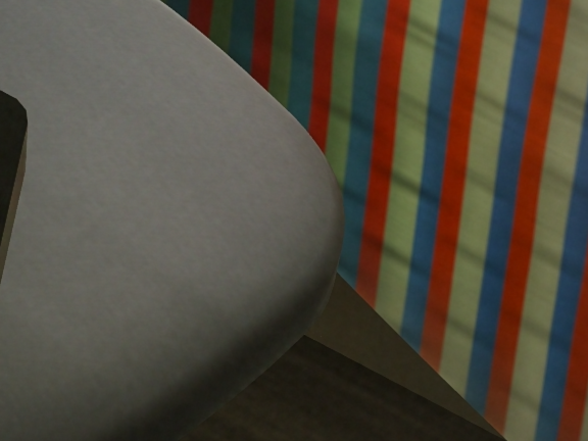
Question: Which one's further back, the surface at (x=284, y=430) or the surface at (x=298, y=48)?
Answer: surface at (x=284, y=430)

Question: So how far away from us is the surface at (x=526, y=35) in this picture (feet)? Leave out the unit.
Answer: 4.5

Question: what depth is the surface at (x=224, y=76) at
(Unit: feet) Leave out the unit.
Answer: 4.1

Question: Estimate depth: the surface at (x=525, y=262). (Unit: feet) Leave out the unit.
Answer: 4.7

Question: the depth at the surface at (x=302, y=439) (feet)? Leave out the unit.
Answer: 6.1

